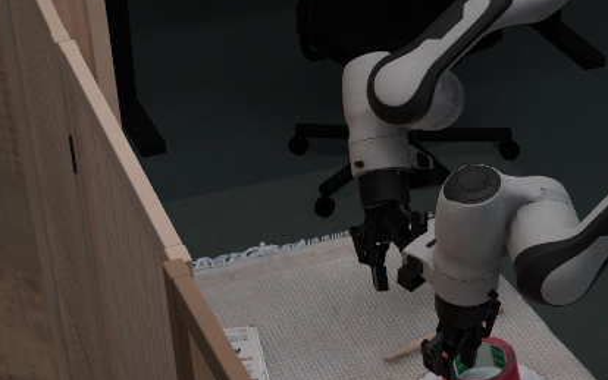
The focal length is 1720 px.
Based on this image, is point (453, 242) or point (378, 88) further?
point (378, 88)

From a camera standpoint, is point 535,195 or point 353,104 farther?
point 353,104

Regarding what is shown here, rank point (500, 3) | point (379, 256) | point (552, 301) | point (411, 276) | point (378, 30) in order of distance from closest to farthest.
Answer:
1. point (552, 301)
2. point (411, 276)
3. point (500, 3)
4. point (379, 256)
5. point (378, 30)

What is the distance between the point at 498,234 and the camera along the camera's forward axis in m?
2.128

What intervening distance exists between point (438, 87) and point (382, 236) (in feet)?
0.814

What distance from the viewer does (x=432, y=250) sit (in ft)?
7.289

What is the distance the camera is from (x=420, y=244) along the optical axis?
2240 millimetres

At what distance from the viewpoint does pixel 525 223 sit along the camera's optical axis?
2110mm

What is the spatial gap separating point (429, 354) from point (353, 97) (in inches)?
17.92

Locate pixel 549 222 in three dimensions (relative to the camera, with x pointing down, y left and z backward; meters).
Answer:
(0.039, -0.300, -2.096)

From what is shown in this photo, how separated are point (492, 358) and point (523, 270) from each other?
345mm

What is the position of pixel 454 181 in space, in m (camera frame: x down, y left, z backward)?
(-0.011, -0.185, -2.114)

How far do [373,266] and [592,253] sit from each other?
0.538 meters

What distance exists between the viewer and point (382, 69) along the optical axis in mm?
2416

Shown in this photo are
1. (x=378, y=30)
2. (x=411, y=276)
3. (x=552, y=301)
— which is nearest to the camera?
(x=552, y=301)

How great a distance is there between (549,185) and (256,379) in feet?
2.118

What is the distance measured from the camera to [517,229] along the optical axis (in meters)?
2.115

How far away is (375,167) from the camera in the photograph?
98.37 inches

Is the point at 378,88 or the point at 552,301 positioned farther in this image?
the point at 378,88

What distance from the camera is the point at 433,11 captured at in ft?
13.988

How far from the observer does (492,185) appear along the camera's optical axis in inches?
82.56

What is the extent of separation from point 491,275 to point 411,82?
1.158 feet

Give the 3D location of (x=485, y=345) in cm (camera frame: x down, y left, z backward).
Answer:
(21.6, -25.2, -238.1)
